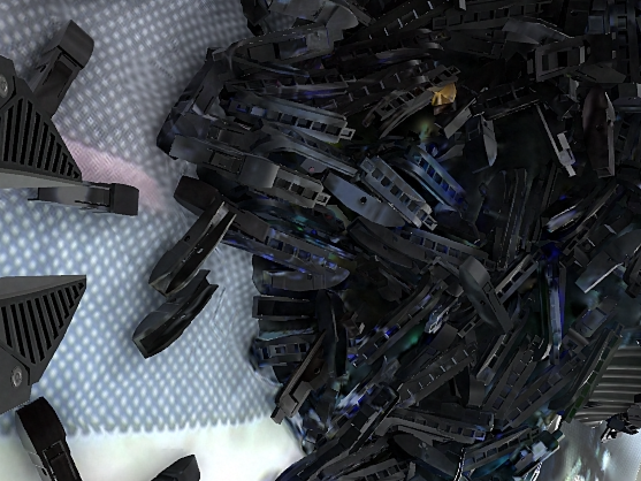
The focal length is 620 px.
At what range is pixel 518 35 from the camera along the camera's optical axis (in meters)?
0.363

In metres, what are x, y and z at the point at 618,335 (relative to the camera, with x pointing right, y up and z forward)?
(0.205, -0.066, 0.434)

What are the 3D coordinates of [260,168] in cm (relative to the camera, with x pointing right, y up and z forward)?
(-3.0, 3.5, 30.5)

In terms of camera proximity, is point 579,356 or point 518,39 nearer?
point 518,39

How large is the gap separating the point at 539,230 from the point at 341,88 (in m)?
0.164

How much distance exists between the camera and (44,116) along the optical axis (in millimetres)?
172

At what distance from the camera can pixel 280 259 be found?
0.333 meters

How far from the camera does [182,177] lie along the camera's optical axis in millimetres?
305

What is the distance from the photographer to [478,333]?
0.443m

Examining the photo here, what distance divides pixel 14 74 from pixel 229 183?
174 mm

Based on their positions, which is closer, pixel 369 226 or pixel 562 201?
pixel 369 226

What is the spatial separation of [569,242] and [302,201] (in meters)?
0.186

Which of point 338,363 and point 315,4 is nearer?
point 315,4

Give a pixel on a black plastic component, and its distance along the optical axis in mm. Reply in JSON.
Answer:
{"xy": [211, 92], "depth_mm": 304}

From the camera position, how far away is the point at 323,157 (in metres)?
0.329

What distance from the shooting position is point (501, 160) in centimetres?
39.8

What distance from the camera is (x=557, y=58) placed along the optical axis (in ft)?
1.070

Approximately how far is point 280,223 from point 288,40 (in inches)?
3.74
